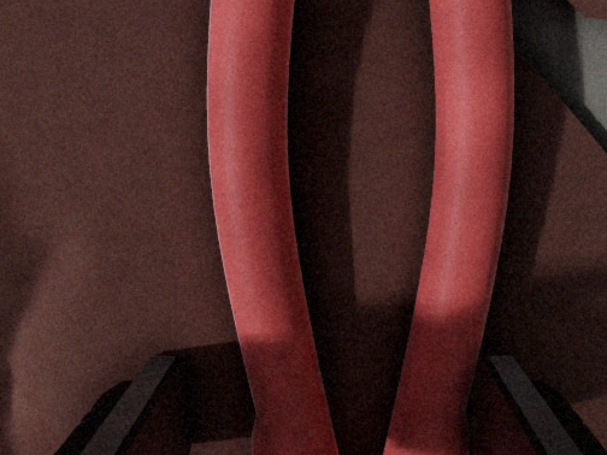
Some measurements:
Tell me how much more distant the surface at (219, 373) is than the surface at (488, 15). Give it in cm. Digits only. 2.7
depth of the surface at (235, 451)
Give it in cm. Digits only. 12.8
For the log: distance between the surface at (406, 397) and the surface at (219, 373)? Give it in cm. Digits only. 3.8
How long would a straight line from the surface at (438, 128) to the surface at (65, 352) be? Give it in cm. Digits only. 8.6
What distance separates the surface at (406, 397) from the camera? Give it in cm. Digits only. 11.4
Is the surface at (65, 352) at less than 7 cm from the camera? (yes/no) No.
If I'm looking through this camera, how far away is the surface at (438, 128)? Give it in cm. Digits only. 10.4
